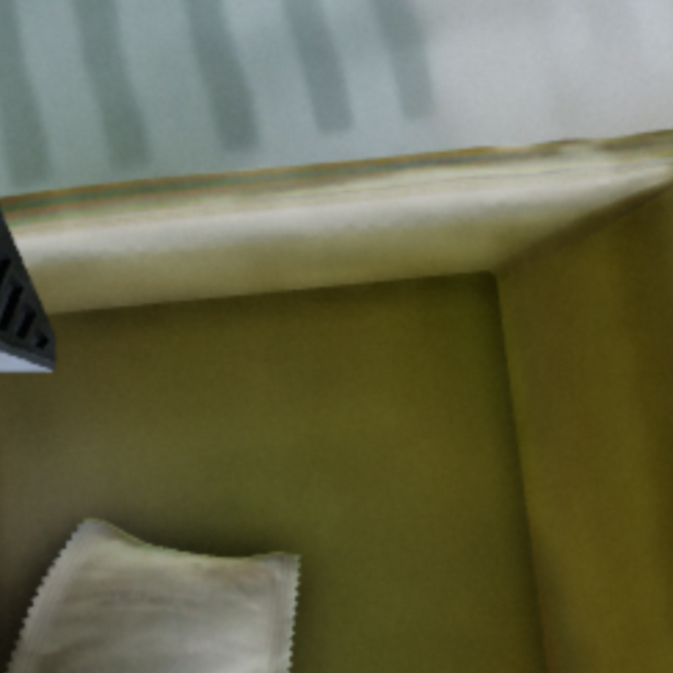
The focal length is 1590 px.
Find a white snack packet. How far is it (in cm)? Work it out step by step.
Position in the image: (114, 591)
Edge pixels: (25, 618), (291, 654)
Span in pixels = sqrt((291 - 25)**2 + (654 - 618)**2) = 268 px
Actual span ~ 5.9 cm
Distance = focal length * actual span / span in pixels = 1590 * 5.9 / 268 = 35.0 cm
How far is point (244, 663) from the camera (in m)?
0.351
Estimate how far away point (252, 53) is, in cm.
39.8
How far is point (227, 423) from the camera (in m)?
0.383
